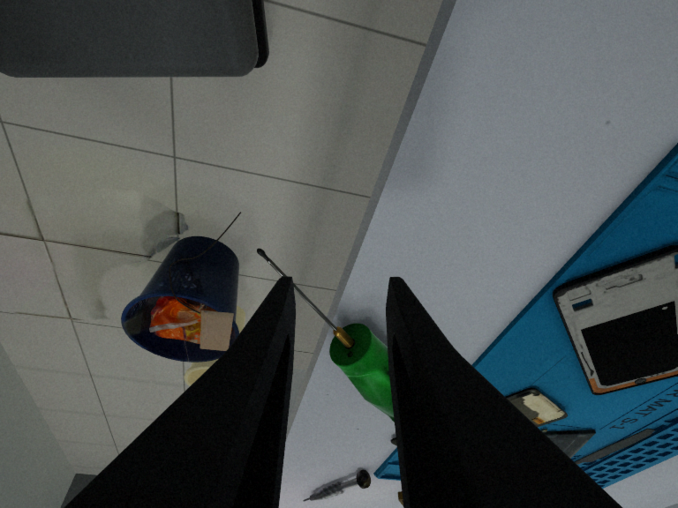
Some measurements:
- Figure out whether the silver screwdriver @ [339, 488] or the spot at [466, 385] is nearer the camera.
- the spot at [466, 385]
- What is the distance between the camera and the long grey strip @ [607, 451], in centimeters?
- roughly 41.3 centimetres
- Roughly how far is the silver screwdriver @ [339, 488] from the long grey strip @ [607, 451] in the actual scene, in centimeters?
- roughly 30.1 centimetres
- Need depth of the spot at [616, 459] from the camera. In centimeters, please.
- roughly 42.5 centimetres
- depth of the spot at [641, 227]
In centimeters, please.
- roughly 20.8 centimetres
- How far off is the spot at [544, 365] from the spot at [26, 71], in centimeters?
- roughly 89.9 centimetres
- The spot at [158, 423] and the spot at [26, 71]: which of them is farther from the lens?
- the spot at [26, 71]
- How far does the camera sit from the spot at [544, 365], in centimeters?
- roughly 30.2 centimetres
